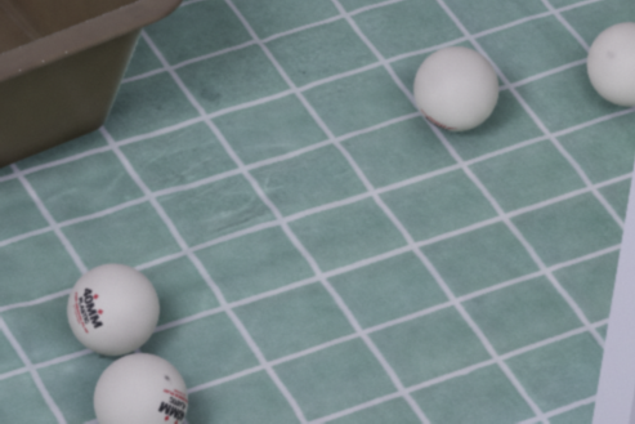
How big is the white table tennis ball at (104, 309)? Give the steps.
Real size ≈ 4.0 cm
Endpoints: (66, 309), (159, 309)
Size in the image = 159 - 66 = 93 px
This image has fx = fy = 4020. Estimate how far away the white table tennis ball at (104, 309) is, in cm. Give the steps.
Distance = focal length * real size / size in the image = 4020 * 4.0 / 93 = 172.9 cm
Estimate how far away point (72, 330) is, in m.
1.759
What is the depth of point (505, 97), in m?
1.927
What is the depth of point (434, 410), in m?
1.762
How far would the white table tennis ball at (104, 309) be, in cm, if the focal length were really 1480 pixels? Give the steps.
Distance = focal length * real size / size in the image = 1480 * 4.0 / 93 = 63.7 cm
